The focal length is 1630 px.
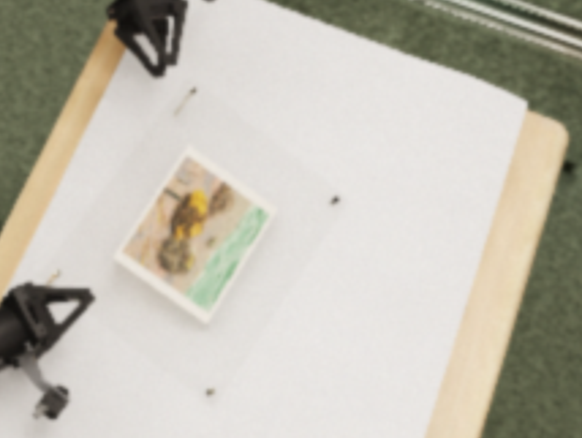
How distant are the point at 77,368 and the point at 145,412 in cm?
9.1

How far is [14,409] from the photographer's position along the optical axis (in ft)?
5.808

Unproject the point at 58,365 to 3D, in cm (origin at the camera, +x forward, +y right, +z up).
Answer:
(180.6, -25.9, -16.4)

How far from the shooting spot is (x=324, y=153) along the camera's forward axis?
2.017 m

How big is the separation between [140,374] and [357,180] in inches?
15.02

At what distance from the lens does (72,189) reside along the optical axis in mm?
1926

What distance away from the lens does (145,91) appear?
2.016 metres

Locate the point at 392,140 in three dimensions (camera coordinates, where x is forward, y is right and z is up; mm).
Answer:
(2046, 127, 98)

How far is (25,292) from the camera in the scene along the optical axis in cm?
171.2

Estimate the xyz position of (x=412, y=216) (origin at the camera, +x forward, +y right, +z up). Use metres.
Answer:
(1.994, 0.147, 0.003)

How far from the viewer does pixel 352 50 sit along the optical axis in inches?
82.94

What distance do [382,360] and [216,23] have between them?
0.502m

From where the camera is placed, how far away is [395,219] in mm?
1987

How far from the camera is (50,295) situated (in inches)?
69.34

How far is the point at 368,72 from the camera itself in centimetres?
209.4
